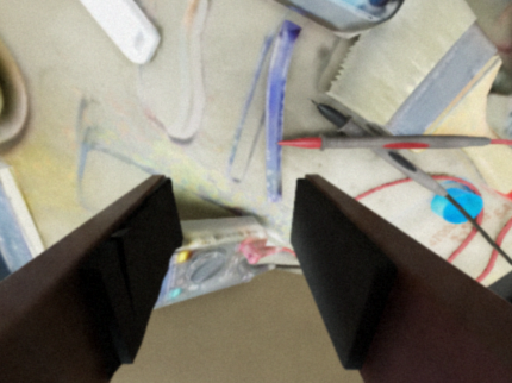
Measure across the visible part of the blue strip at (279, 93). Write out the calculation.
Physical span ≈ 14.5 cm
Edges: (267, 202), (288, 20)
Apparent span = √((288 - 267)² + (202 - 20)²) = 183 px
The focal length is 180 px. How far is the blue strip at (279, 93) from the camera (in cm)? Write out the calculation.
Depth = focal length × physical span / apparent span = 180 × 14.5 / 183 = 14.3 cm
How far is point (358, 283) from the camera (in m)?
0.030
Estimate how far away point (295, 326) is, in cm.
16.2
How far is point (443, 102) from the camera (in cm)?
13.1
